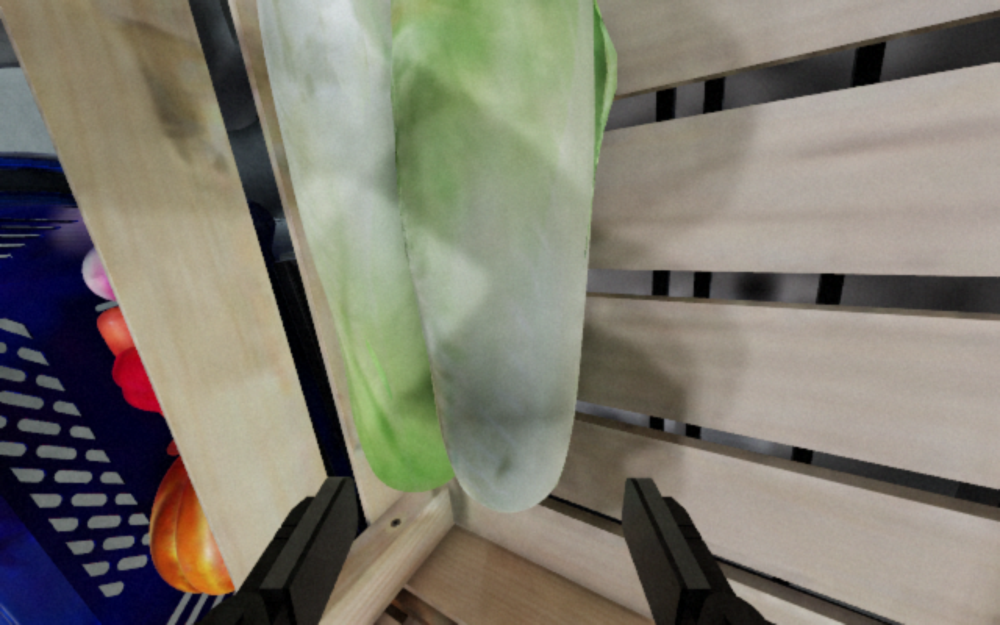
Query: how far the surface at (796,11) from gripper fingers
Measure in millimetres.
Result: 185mm.
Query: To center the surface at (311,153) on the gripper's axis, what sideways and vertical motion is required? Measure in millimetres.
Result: Left: 80mm, up: 110mm.
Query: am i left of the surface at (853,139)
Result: Yes.
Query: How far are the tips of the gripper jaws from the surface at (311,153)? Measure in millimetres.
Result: 157mm.
